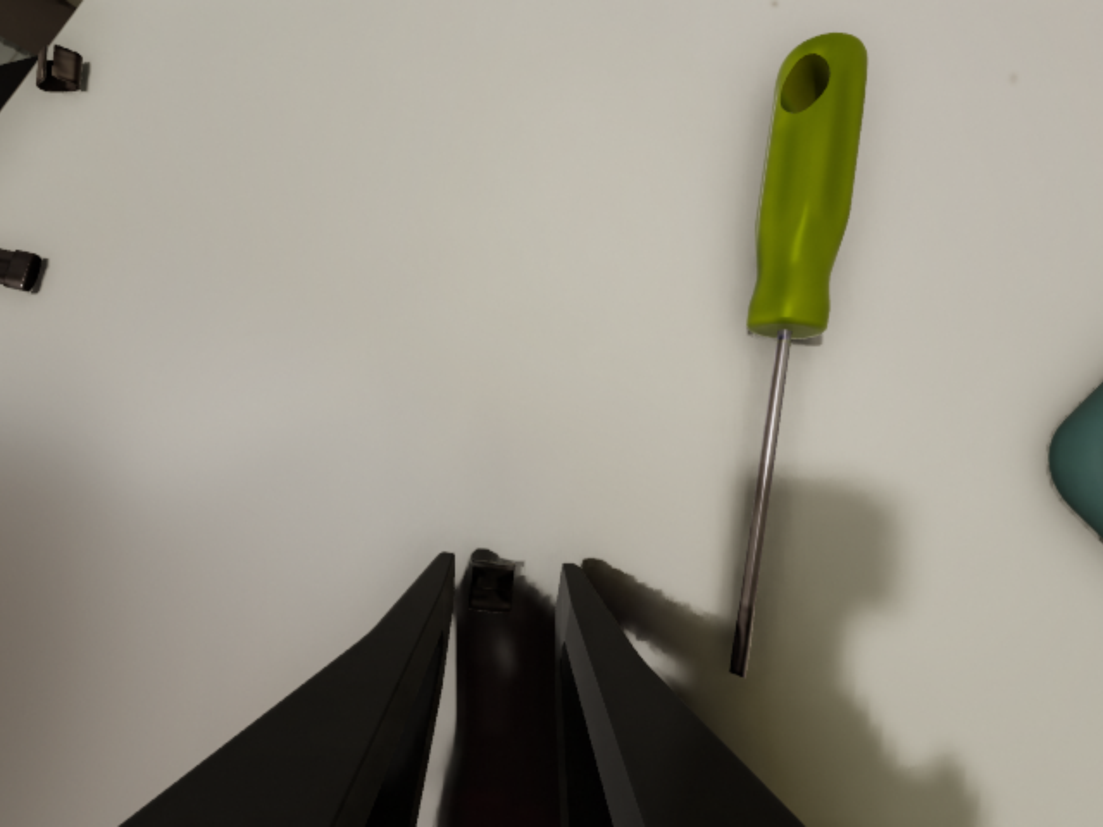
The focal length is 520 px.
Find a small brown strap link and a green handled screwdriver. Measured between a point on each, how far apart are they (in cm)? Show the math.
Small brown strap link: at (68, 68), depth ≈ 13.4 cm
Green handled screwdriver: at (807, 104), depth ≈ 12.7 cm
Offset across the image ≈ 18.7 cm
Depth offset = 13.4 − 12.7 = 0.7 cm
Straight-line distance = √(offset across the image² + depth offset²) = √(18.7² + 0.7²) = 18.7 cm
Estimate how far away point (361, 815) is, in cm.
5.2
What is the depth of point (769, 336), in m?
0.125
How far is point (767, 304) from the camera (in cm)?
11.4
